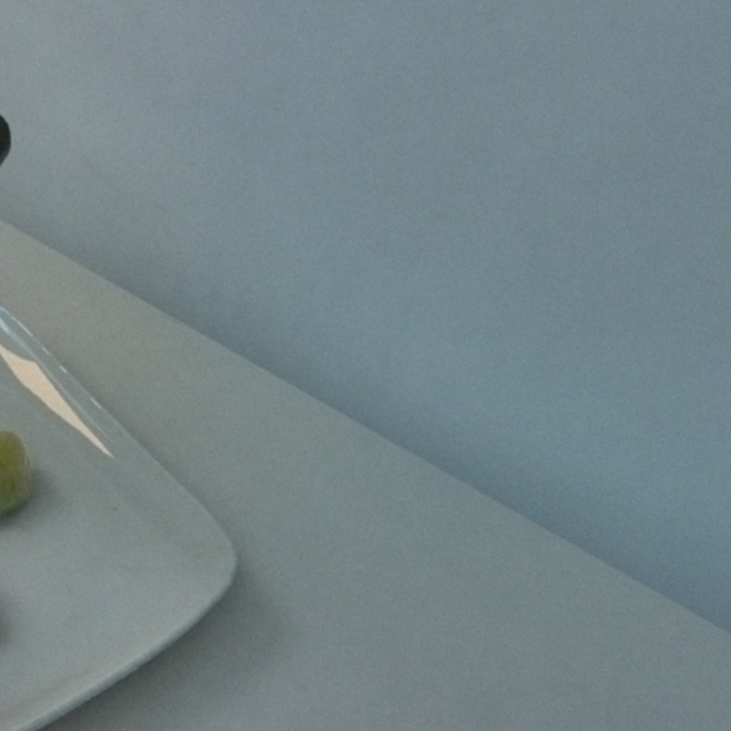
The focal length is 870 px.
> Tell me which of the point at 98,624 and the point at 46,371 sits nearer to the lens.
Looks like the point at 98,624.
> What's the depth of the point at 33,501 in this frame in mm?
Maybe 343 mm.
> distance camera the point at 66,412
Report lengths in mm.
Roughly 388 mm.
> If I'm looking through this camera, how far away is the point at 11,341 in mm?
406 mm or so.
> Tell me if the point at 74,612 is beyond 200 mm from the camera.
Yes.
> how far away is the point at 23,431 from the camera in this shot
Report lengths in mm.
Approximately 376 mm.
